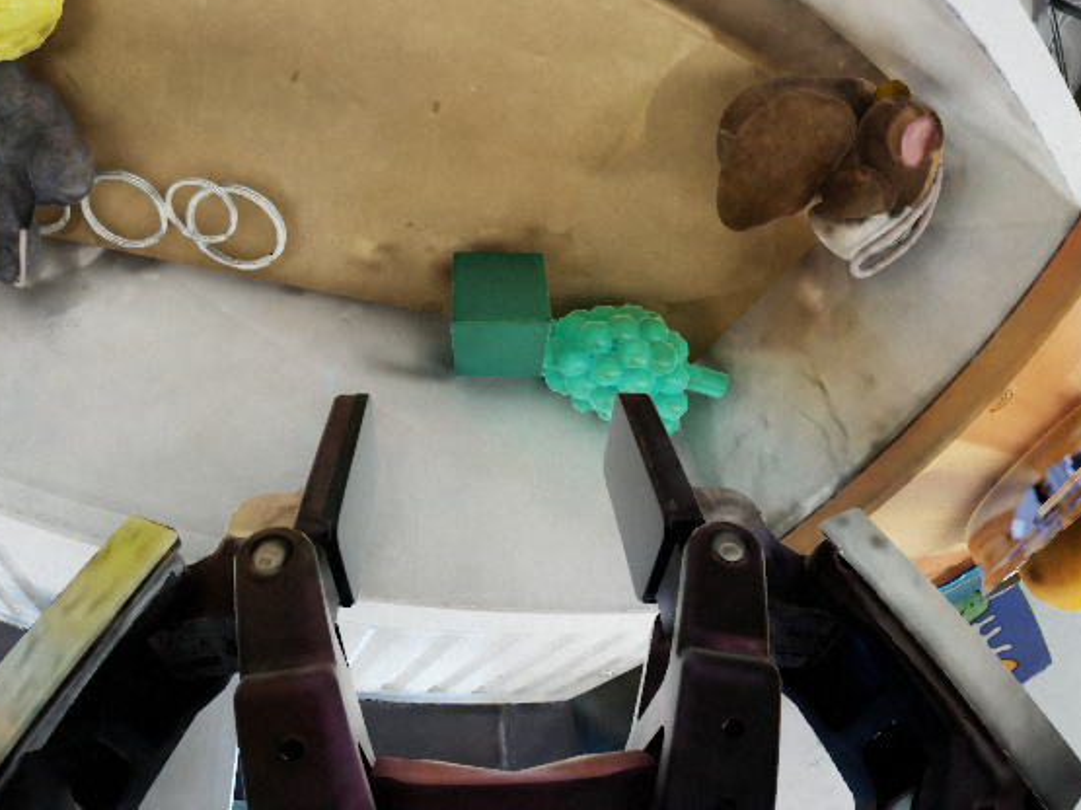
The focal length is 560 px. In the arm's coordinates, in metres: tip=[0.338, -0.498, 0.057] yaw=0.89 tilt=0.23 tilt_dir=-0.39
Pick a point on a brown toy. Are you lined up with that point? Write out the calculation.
Brown toy: at (857, 158)
Where the gripper would land: (470, 232)
Offset right in the picture: about 0.084 m
Offset up in the picture: about 0.053 m
Picture right, in the arm's axes = (cos(yaw), sin(yaw)) = (cos(0.89), sin(0.89)) = (0.629, 0.777)
Picture up, in the arm's axes = (-sin(yaw), cos(yaw)) = (-0.777, 0.629)
Move = offset right * picture right + offset up * picture up = 0.084 * (0.629, 0.777) + 0.053 * (-0.777, 0.629) = (0.012, 0.099) m
New position = tip + move = (0.338, -0.498) + (0.012, 0.099) = (0.350, -0.399) m
Length of the move = sqrt(0.012^2 + 0.099^2) = 0.100 m
Lined up (within 0.02 m)? 0.100 >= 0.02, so no
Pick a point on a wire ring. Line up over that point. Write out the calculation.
Wire ring: at (98, 178)
Where the gripper would land: (470, 232)
Offset right in the picture: about -0.114 m
Offset up in the picture: about 0.034 m
Picture right, in the arm's axes = (cos(yaw), sin(yaw)) = (cos(0.89), sin(0.89)) = (0.629, 0.777)
Picture up, in the arm's axes = (-sin(yaw), cos(yaw)) = (-0.777, 0.629)
Move = offset right * picture right + offset up * picture up = -0.114 * (0.629, 0.777) + 0.034 * (-0.777, 0.629) = (-0.098, -0.067) m
New position = tip + move = (0.338, -0.498) + (-0.098, -0.067) = (0.240, -0.565) m
Length of the move = sqrt((-0.098)^2 + (-0.067)^2) = 0.119 m
Lined up to begin with (within 0.02 m)? 0.119 >= 0.02, so no
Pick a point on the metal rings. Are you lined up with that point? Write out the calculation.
Metal rings: at (279, 248)
Where the gripper would land: (470, 232)
Offset right in the picture: about -0.060 m
Offset up in the picture: about 0.001 m
Picture right, in the arm's axes = (cos(yaw), sin(yaw)) = (cos(0.89), sin(0.89)) = (0.629, 0.777)
Picture up, in the arm's axes = (-sin(yaw), cos(yaw)) = (-0.777, 0.629)
Move = offset right * picture right + offset up * picture up = -0.060 * (0.629, 0.777) + 0.001 * (-0.777, 0.629) = (-0.039, -0.046) m
New position = tip + move = (0.338, -0.498) + (-0.039, -0.046) = (0.299, -0.544) m
Length of the move = sqrt((-0.039)^2 + (-0.046)^2) = 0.060 m
Lined up (within 0.02 m)? 0.060 >= 0.02, so no
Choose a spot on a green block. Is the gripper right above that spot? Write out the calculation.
Green block: at (513, 333)
Where the gripper would land: (470, 232)
Offset right in the picture: about 0.011 m
Offset up in the picture: about -0.018 m
Picture right, in the arm's axes = (cos(yaw), sin(yaw)) = (cos(0.89), sin(0.89)) = (0.629, 0.777)
Picture up, in the arm's axes = (-sin(yaw), cos(yaw)) = (-0.777, 0.629)
Move = offset right * picture right + offset up * picture up = 0.011 * (0.629, 0.777) + (-0.018) * (-0.777, 0.629) = (0.021, -0.003) m
New position = tip + move = (0.338, -0.498) + (0.021, -0.003) = (0.359, -0.501) m
Length of the move = sqrt(0.021^2 + (-0.003)^2) = 0.021 m
Lined up (within 0.02 m)? 0.021 >= 0.02, so no
